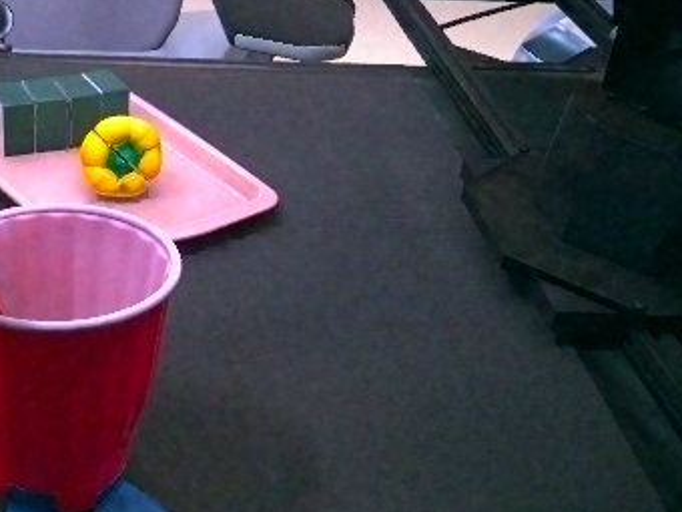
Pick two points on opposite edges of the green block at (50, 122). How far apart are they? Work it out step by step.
Actual size ≈ 5.0 cm
Edge pixels: (42, 78), (55, 150)
Apparent size = sqrt((55 - 42)^2 + (150 - 78)^2) = 73 px
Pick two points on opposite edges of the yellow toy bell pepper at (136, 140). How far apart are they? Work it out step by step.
Actual size ≈ 4.2 cm
Edge pixels: (112, 116), (160, 164)
Apparent size = sqrt((160 - 112)^2 + (164 - 116)^2) = 68 px
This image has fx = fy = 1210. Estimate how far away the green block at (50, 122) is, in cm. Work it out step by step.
Distance from the camera = focal length * actual size / apparent size = 1210 * 5.0 / 73 = 82.9 cm
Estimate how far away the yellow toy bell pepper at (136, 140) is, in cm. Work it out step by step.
Distance from the camera = focal length * actual size / apparent size = 1210 * 4.2 / 68 = 74.7 cm
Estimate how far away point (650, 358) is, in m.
0.626
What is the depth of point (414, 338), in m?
0.656
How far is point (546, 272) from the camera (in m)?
0.666
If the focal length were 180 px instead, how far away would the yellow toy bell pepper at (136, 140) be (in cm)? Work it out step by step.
Distance from the camera = focal length * actual size / apparent size = 180 * 4.2 / 68 = 11.1 cm
